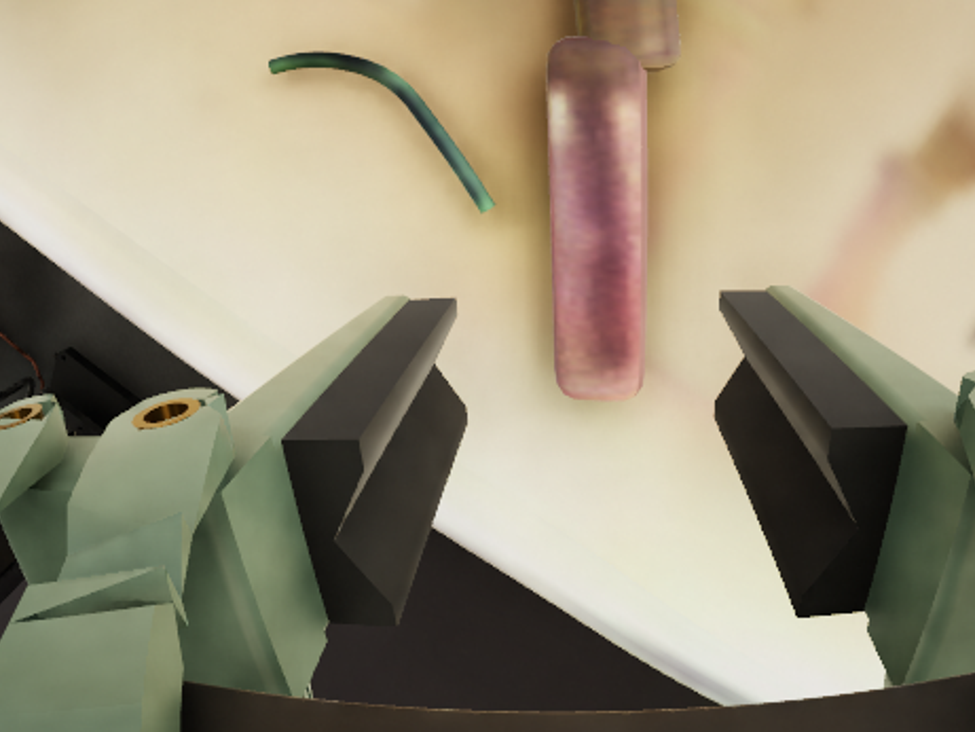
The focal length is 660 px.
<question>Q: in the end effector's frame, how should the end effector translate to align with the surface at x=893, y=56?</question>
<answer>right 6.3 centimetres, up 5.6 centimetres</answer>
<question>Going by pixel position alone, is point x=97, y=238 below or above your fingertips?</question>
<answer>above</answer>
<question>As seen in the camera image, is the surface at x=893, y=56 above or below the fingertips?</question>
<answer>above</answer>
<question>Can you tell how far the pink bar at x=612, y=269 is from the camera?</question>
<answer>roughly 12.2 centimetres</answer>
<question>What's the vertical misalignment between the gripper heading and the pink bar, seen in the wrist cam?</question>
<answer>up 0.9 centimetres</answer>
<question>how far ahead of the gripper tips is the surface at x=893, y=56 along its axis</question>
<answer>roughly 3.3 centimetres</answer>
